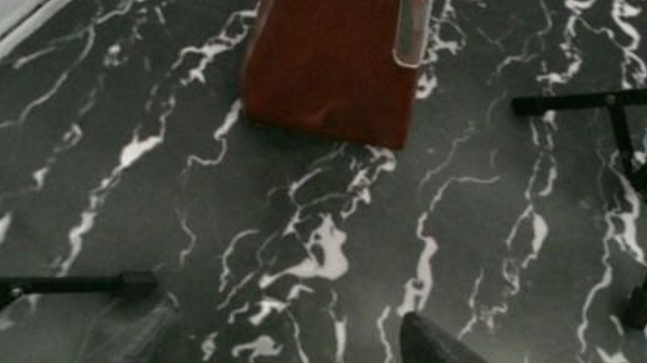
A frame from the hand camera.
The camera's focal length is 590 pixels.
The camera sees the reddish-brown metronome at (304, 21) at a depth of 30.7 cm.
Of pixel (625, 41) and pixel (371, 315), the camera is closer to pixel (371, 315).
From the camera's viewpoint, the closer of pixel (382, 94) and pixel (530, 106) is pixel (382, 94).
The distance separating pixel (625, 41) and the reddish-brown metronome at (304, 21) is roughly 30.4 cm.
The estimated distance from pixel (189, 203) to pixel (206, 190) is 1.2 cm.
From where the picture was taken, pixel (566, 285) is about 33.7 cm away.
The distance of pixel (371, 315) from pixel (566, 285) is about 11.6 cm.
